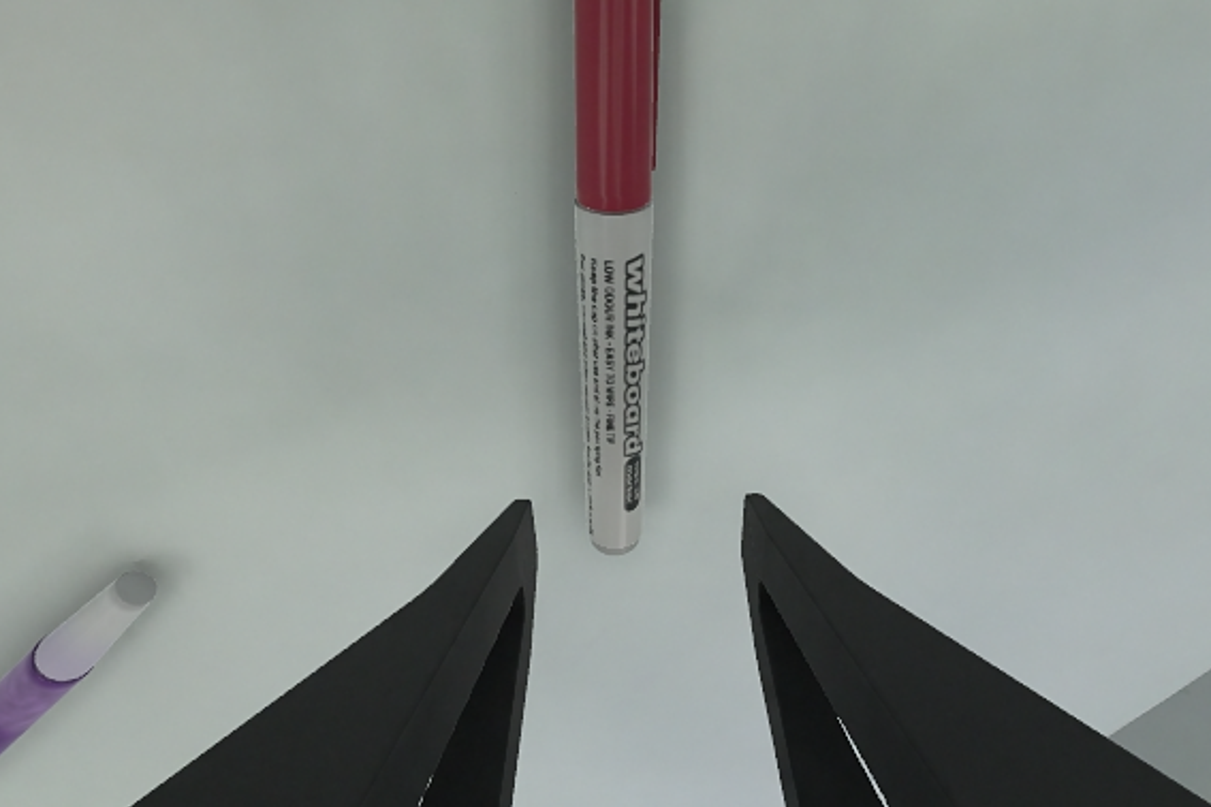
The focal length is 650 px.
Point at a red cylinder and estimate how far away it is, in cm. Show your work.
Pixel: (618, 33)
Endpoints: (575, 78), (657, 78)
Apparent size = 657 − 575 = 82 px
Actual size ≈ 1.5 cm
Depth = focal length × actual size / apparent size = 650 × 1.5 / 82 = 11.9 cm
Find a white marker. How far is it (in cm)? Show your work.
Pixel: (609, 361)
Endpoints: (580, 376), (647, 376)
Apparent size = 647 − 580 = 67 px
Actual size ≈ 1.6 cm
Depth = focal length × actual size / apparent size = 650 × 1.6 / 67 = 15.5 cm
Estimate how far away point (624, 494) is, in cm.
17.0
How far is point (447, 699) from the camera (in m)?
0.066
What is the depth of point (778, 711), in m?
0.093
